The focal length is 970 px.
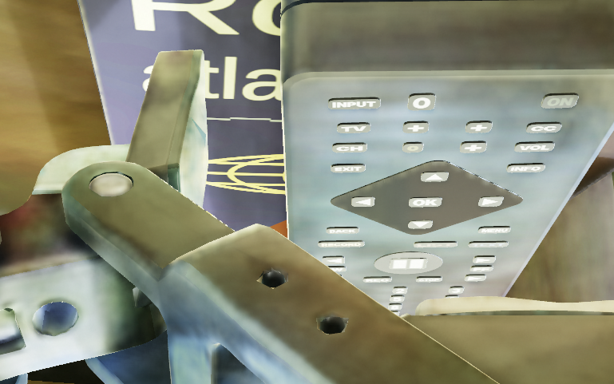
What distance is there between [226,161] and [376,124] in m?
0.080

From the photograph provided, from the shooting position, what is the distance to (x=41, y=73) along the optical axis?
0.252 m

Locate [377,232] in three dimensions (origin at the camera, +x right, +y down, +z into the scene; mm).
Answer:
(15, 9, 205)

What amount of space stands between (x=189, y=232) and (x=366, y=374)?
0.031 m

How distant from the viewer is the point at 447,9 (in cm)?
14.7

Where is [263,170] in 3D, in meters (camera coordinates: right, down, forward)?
(-0.011, -0.005, 0.237)

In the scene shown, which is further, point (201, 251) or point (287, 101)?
point (287, 101)

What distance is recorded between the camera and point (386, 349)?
8.3 cm

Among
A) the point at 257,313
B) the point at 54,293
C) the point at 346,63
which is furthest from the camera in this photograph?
the point at 346,63

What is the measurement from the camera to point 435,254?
21.7 centimetres

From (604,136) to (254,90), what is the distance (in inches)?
2.76

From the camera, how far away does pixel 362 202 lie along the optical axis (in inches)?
7.40

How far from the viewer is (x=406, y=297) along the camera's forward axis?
24.9cm

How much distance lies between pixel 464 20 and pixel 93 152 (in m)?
0.059

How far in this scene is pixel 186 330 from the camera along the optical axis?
0.097 meters

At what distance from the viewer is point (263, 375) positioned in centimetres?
8.7

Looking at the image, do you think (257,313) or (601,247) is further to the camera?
(601,247)

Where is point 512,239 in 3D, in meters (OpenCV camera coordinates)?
(0.044, 0.010, 0.209)

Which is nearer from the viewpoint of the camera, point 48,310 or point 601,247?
point 48,310

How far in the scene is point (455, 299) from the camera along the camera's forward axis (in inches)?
4.00

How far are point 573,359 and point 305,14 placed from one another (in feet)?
0.241

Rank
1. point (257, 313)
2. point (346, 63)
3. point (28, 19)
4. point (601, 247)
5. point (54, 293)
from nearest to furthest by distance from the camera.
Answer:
point (257, 313)
point (54, 293)
point (346, 63)
point (28, 19)
point (601, 247)

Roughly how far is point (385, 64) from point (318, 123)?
19 mm
